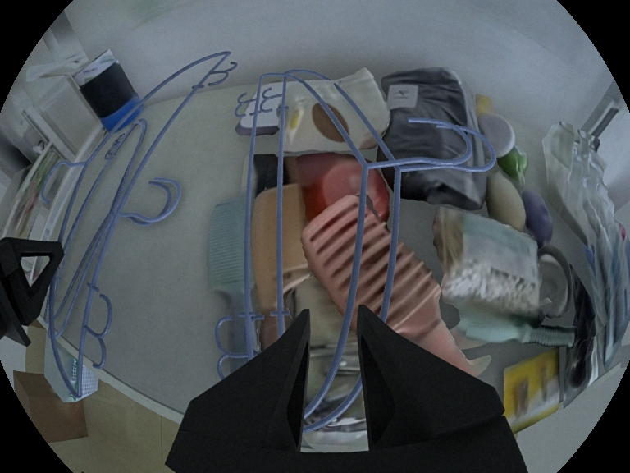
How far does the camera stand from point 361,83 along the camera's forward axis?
0.821ft

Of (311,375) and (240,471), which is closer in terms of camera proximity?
(240,471)

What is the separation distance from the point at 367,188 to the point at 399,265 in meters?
0.081

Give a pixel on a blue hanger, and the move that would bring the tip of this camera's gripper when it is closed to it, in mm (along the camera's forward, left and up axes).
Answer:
(395, 163), offset (84, -63, 104)

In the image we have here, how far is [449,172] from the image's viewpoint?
197 mm

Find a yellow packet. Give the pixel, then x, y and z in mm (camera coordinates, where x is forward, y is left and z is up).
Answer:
[540, 370], at (133, -238, -142)

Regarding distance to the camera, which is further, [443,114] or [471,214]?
[443,114]

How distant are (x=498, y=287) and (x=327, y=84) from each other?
29.7 cm

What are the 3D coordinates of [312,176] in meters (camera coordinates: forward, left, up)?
(0.220, 0.003, 0.057)

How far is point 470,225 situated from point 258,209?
0.202m

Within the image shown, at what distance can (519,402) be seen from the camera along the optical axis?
12.4 cm

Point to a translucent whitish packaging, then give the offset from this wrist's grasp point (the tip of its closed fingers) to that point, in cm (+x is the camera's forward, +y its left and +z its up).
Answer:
[567,158], offset (9.3, -40.1, 16.5)

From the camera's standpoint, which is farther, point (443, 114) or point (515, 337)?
point (443, 114)

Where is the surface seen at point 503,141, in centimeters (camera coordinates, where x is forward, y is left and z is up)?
(22.5, -25.5, 12.8)

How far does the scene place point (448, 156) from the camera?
0.665 ft

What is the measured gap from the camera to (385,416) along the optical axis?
0.068 metres

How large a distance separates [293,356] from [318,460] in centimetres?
3.5

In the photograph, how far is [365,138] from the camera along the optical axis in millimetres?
238

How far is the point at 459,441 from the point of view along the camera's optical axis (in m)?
0.025

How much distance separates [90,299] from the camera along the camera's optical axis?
0.373 ft
